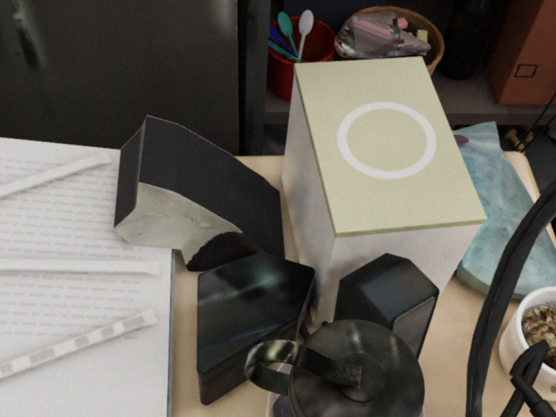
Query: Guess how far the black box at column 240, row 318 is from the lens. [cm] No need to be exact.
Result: 51
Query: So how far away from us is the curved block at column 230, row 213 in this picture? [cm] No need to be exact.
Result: 56
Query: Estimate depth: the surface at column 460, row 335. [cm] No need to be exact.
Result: 59
